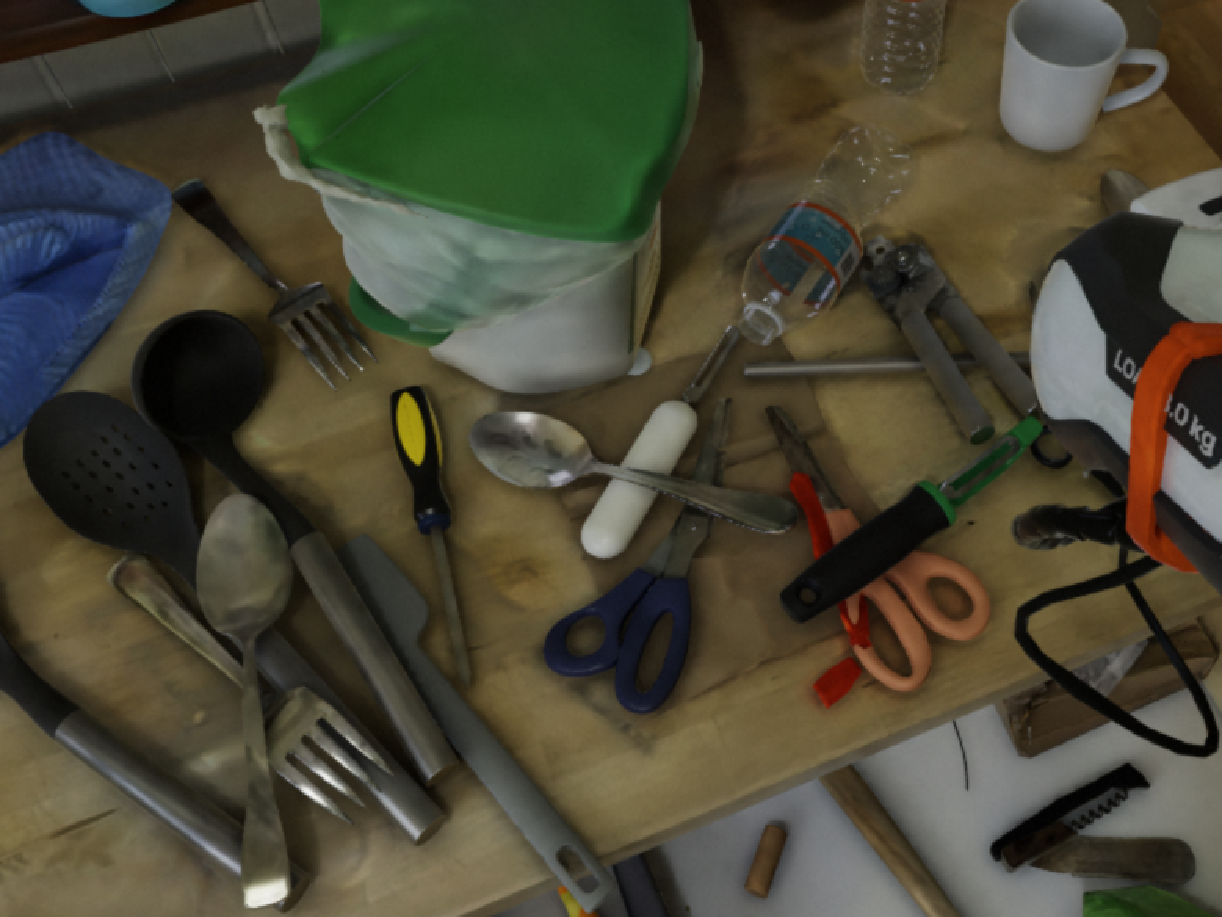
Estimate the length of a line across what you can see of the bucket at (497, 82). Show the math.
Real size ~ 20.8 cm
Opposite edges: (282, 90), (678, 162)
Size in the image = sqrt((678 - 282)**2 + (162 - 90)**2) = 402 px
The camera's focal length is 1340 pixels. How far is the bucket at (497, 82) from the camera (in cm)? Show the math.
Distance from the camera = focal length * real size / size in the image = 1340 * 20.8 / 402 = 69.3 cm
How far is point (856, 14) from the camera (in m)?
1.084
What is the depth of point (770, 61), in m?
1.050
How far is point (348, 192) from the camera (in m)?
0.674
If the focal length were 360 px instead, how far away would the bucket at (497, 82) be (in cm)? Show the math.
Distance from the camera = focal length * real size / size in the image = 360 * 20.8 / 402 = 18.6 cm
